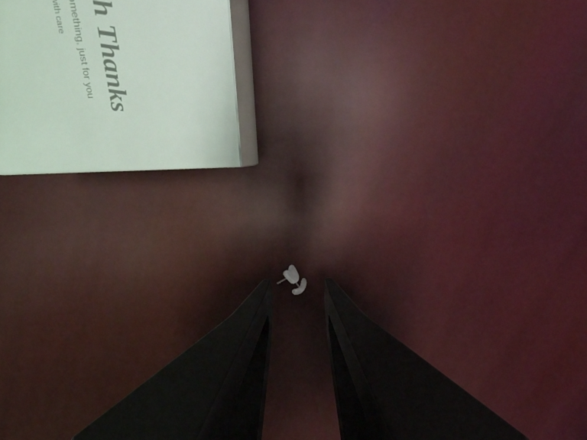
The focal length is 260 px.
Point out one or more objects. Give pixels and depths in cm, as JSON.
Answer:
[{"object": "earring", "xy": [290, 276], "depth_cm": 12.1}]

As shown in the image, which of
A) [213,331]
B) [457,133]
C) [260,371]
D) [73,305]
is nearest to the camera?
[213,331]

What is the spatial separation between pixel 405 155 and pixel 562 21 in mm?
76

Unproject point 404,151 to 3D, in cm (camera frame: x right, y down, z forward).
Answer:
(4.9, -3.0, 11.5)

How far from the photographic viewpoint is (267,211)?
12.3 centimetres

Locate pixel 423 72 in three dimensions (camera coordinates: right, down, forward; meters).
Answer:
(0.054, -0.061, 0.108)

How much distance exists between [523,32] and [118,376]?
251mm

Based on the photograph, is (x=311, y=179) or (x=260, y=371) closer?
(x=260, y=371)

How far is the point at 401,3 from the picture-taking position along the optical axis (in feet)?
0.34

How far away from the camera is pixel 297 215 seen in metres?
0.12

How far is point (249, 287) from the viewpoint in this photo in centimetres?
13.2

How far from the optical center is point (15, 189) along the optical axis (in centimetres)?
12.3

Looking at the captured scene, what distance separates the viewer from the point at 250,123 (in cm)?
10.0

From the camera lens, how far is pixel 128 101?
0.08 metres

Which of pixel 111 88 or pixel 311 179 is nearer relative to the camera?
pixel 111 88

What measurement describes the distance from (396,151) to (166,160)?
9.2 centimetres

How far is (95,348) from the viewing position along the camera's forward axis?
0.464 feet

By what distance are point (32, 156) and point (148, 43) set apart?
5.2 cm
